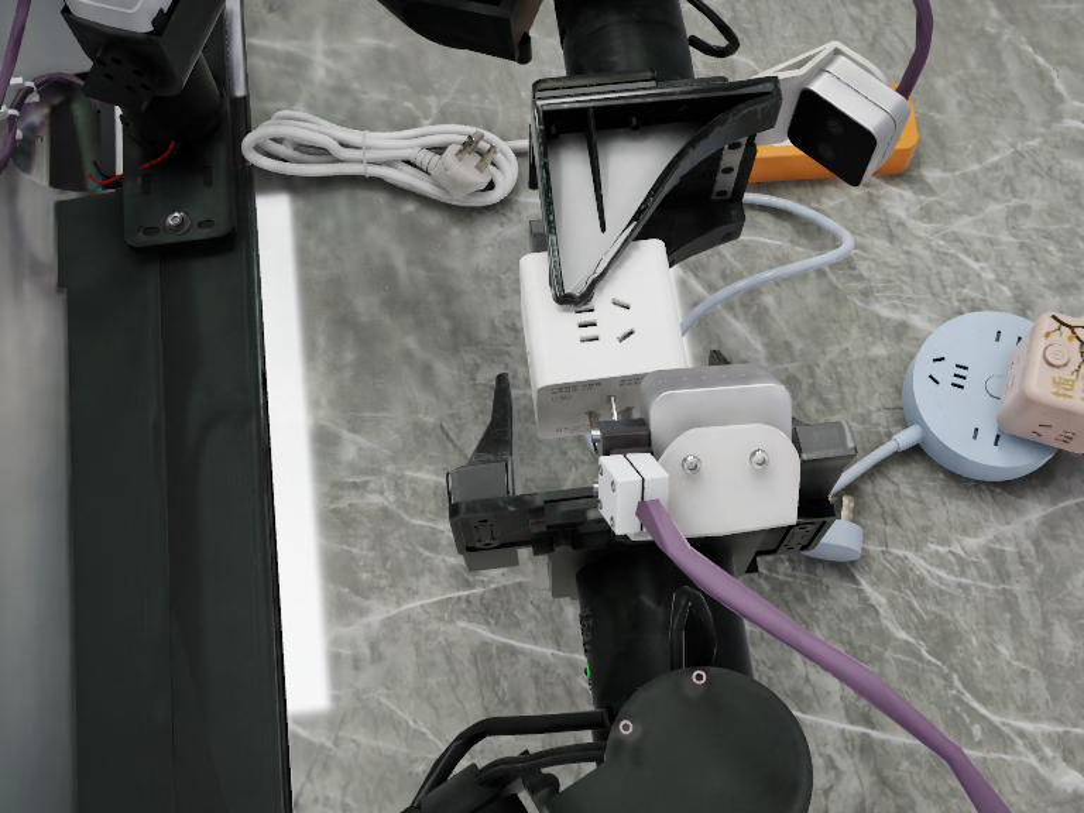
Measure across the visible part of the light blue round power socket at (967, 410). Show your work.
True size ≈ 9.8 cm
Edges: (948, 320), (982, 479)
Size in the image = √((982 - 948)² + (479 - 320)²) = 163 px
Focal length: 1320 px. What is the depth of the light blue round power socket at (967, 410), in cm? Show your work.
Depth = focal length × true size / size in the image = 1320 × 9.8 / 163 = 79.4 cm
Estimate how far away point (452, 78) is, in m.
0.91
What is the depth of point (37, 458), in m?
0.81
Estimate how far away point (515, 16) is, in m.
0.61
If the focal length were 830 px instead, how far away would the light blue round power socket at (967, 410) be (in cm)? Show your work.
Depth = focal length × true size / size in the image = 830 × 9.8 / 163 = 49.9 cm
